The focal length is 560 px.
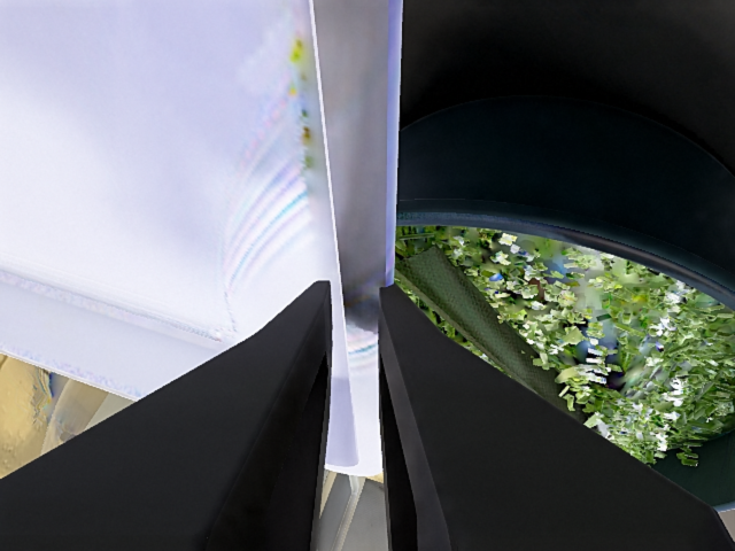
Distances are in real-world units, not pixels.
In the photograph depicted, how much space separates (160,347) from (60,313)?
0.049 metres

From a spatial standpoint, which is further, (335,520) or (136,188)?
(335,520)

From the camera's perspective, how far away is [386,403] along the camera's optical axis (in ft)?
0.318

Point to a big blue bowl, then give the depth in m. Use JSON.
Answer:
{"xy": [635, 177], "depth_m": 0.293}

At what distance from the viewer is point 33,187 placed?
17.5 centimetres

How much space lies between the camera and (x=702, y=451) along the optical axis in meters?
0.438

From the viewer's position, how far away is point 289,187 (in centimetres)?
13.2

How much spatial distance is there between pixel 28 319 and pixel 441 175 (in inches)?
8.29

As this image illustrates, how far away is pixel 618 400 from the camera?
0.357 meters

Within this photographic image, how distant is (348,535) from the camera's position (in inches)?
42.51

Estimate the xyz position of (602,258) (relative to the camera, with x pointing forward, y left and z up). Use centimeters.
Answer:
(31.9, -13.4, 0.9)

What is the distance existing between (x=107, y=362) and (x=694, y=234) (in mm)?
276

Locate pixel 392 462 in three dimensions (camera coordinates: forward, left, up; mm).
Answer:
(91, -4, -30)

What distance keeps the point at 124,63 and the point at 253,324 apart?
0.337ft

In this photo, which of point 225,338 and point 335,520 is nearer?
point 225,338

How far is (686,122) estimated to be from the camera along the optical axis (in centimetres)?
34.4

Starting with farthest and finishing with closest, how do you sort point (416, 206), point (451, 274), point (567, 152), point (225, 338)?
1. point (451, 274)
2. point (567, 152)
3. point (416, 206)
4. point (225, 338)

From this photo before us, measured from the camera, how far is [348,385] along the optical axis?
0.208 meters
